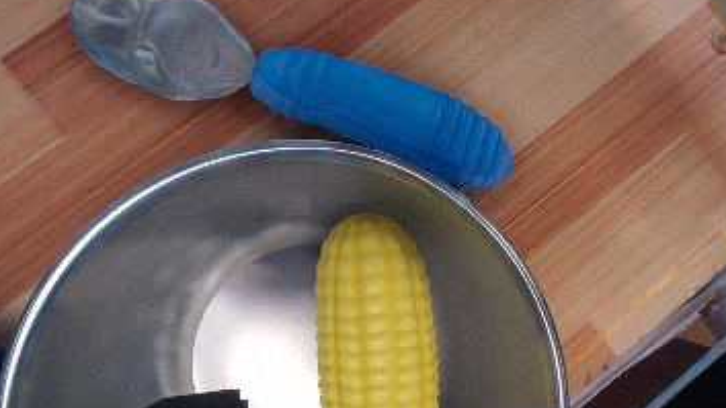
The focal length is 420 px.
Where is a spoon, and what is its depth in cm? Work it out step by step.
Pixel: (353, 97)
Endpoints: (72, 3), (510, 175)
Span in the image = √((510 - 72)² + (175 - 3)²) = 471 px
Actual span ≈ 13.4 cm
Depth = focal length · actual span / span in the image = 420 · 13.4 / 471 = 11.9 cm
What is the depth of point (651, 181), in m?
0.145
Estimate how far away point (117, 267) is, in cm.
9.8
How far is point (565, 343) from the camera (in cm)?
14.1
